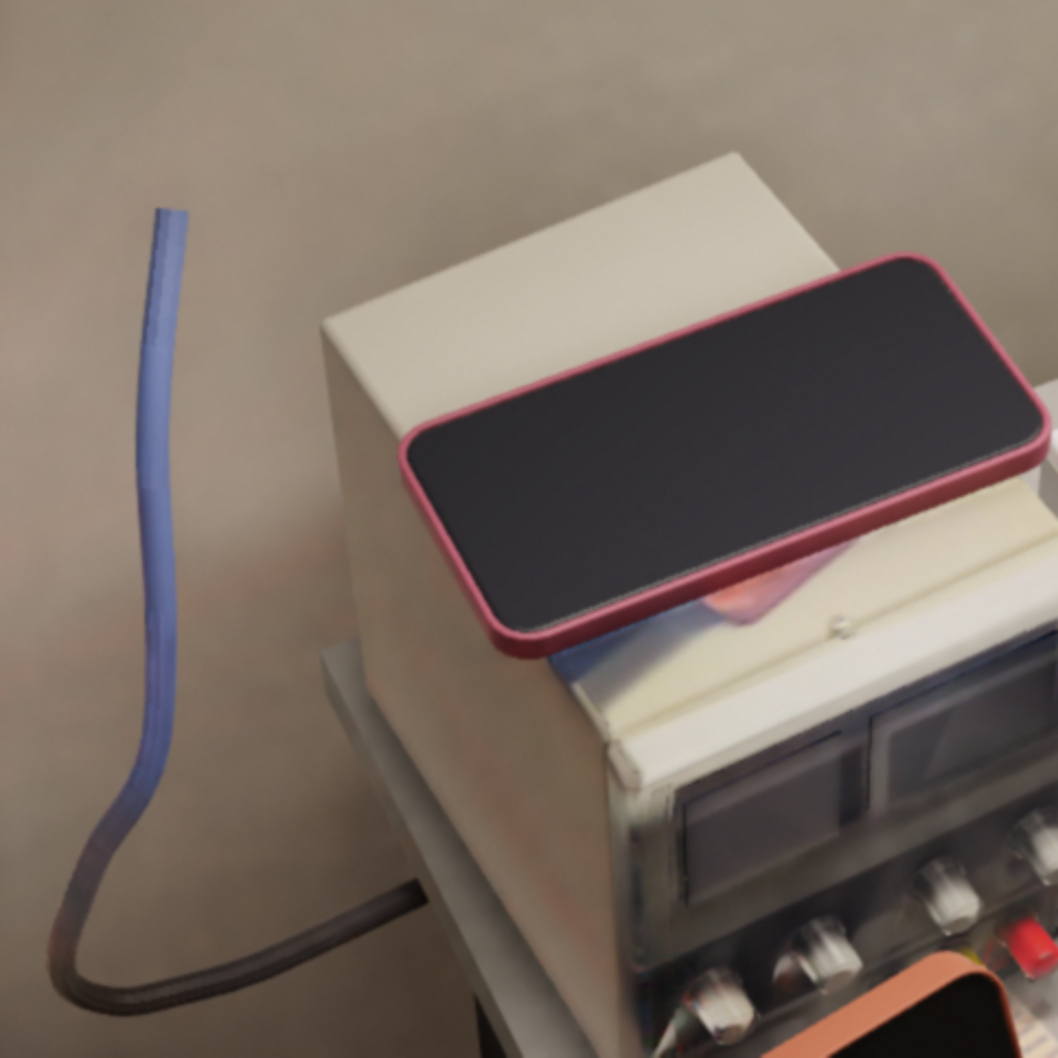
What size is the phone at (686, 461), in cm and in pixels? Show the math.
Actual size: about 14.9 cm
Edge pixels: (442, 556), (998, 341)
Size in pixels = sqrt((998 - 442)^2 + (556 - 341)^2) = 596 px
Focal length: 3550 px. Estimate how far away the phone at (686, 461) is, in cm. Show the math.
Distance = focal length * actual size / size in pixels = 3550 * 14.9 / 596 = 88.8 cm
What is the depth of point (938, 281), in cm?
89.3
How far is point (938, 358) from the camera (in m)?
0.875
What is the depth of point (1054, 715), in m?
0.868
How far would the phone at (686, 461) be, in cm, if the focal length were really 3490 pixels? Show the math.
Distance = focal length * actual size / size in pixels = 3490 * 14.9 / 596 = 87.2 cm
